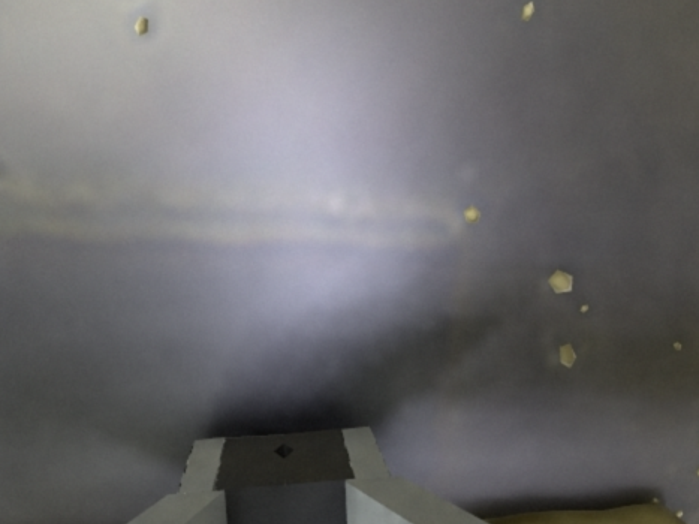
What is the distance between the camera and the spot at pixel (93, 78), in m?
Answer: roughly 0.064 m
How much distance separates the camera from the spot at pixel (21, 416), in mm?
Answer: roughly 78 mm
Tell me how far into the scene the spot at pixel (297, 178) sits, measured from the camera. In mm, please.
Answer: roughly 73 mm
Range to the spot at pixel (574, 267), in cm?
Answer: roughly 8.5 cm
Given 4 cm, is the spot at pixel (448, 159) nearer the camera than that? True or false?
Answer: false
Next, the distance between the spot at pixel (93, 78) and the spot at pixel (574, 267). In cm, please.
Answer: roughly 7.8 cm
